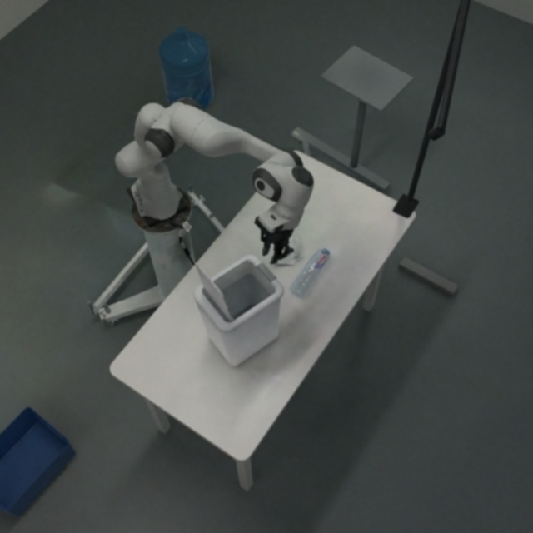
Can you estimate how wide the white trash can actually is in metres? 0.29
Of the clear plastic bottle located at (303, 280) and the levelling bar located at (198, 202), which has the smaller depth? clear plastic bottle
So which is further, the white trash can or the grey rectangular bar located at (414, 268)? grey rectangular bar
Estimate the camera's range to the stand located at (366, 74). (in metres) 3.23
